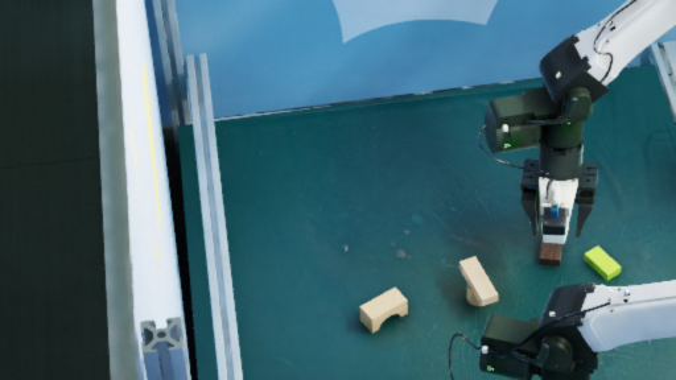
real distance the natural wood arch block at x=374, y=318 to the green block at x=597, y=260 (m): 0.32
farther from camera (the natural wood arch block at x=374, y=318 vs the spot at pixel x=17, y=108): spot at pixel x=17, y=108
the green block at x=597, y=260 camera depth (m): 2.64
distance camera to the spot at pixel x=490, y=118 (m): 2.52
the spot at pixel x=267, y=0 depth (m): 2.79
